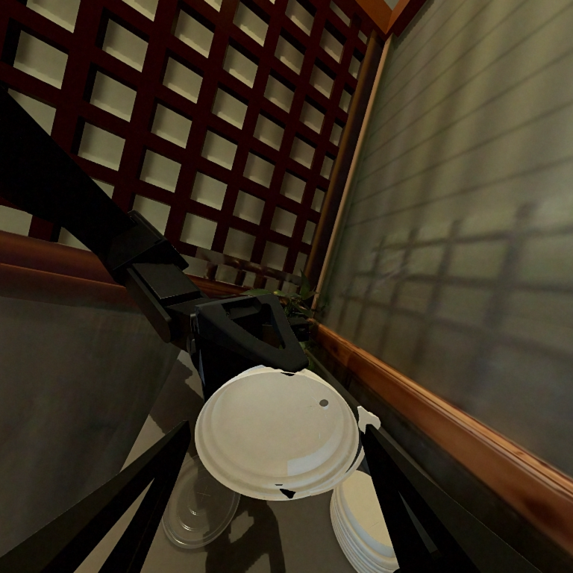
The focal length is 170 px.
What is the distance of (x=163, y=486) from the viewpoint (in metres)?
0.078

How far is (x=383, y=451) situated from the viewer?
0.248 ft

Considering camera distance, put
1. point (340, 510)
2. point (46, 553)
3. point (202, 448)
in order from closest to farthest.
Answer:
point (46, 553) → point (202, 448) → point (340, 510)

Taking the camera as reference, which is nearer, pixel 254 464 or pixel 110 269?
pixel 254 464

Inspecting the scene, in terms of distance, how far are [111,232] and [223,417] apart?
0.396 m

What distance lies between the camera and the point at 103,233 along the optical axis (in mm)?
309

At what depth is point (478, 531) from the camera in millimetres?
47

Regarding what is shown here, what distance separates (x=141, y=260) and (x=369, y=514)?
0.493 meters

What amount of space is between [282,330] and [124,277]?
0.321 m

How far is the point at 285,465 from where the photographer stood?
0.116 metres

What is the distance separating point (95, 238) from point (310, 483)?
0.462m

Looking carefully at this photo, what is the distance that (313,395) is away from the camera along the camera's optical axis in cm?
10.9

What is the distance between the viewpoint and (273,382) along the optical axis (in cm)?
10.6

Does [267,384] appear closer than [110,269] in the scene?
Yes

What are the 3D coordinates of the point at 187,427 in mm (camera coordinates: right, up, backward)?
(-56, -80, -95)

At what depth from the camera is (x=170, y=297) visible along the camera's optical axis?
0.252 m

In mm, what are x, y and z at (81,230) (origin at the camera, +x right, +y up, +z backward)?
(-358, 97, -295)
